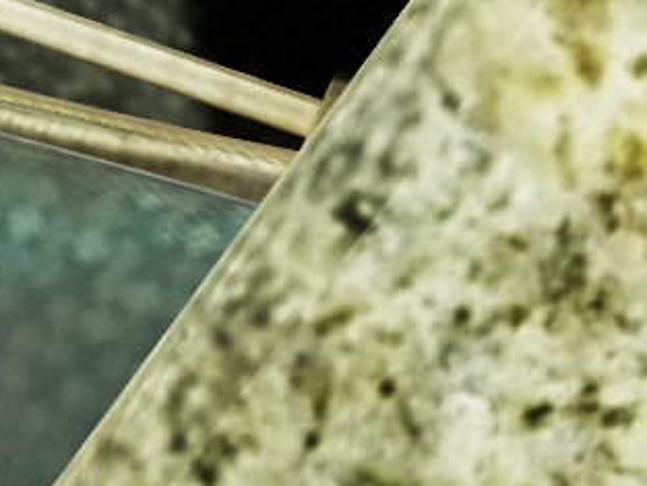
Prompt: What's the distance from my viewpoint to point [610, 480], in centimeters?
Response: approx. 20.4 centimeters

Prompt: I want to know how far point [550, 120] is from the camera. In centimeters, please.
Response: approx. 19.4 centimeters

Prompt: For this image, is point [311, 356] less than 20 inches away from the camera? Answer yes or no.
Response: yes

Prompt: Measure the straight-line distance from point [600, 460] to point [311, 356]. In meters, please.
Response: approx. 0.047 meters

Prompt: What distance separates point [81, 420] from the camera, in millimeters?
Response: approx. 557 millimeters

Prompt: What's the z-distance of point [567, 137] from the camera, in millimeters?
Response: approx. 194 millimeters

